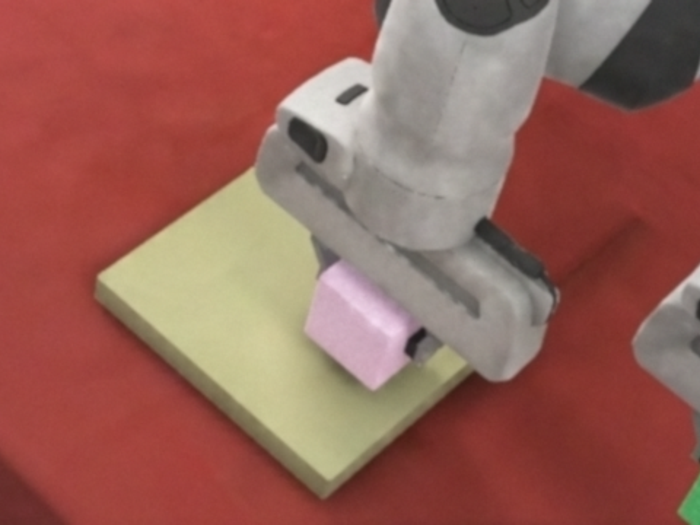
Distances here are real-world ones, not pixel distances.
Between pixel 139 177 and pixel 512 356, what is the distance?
0.330 metres

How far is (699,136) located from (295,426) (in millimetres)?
429

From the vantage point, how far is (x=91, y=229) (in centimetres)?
127.1

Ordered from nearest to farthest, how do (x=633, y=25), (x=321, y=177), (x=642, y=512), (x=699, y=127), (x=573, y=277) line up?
(x=633, y=25) → (x=321, y=177) → (x=642, y=512) → (x=573, y=277) → (x=699, y=127)

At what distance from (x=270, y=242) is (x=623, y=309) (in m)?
0.245

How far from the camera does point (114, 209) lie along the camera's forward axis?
1.285 meters

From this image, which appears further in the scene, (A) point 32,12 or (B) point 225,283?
(A) point 32,12

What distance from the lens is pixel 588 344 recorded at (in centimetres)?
129.1

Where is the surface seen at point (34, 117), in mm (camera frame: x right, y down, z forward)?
(-214, -98, 1321)

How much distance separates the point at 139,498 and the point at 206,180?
0.256 meters

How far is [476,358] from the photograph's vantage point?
3.674 feet

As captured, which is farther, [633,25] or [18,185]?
[18,185]

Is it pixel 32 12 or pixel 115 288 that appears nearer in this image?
pixel 115 288

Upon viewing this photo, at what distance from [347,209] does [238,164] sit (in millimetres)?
213

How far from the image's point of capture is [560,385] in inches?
49.81

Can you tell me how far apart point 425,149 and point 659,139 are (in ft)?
1.455

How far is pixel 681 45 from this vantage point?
1.042 meters

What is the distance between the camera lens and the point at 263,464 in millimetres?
1184

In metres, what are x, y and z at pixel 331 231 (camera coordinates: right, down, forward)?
(-0.011, -0.018, 1.151)

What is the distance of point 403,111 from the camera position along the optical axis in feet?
3.305

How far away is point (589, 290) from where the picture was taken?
132.0 centimetres

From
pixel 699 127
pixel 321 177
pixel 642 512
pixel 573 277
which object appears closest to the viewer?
pixel 321 177

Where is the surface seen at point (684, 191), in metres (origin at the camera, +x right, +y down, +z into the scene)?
(0.239, -0.051, 1.395)
